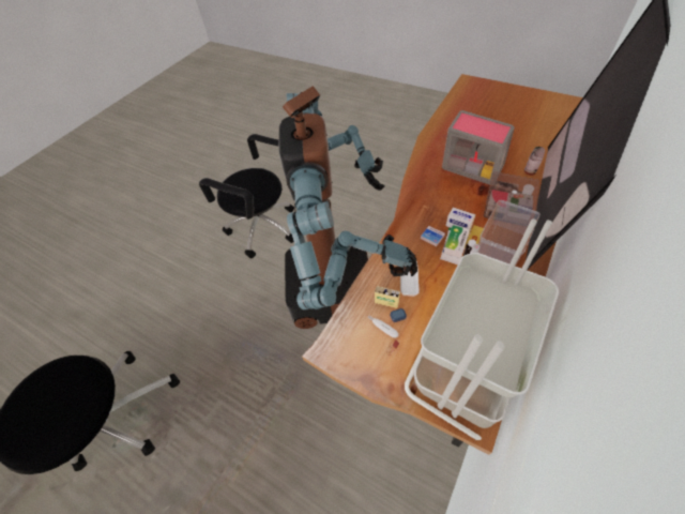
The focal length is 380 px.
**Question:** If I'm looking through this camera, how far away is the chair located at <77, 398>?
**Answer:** 176 centimetres

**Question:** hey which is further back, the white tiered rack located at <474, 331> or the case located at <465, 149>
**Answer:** the case

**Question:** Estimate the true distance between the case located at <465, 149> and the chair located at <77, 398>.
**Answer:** 225 centimetres

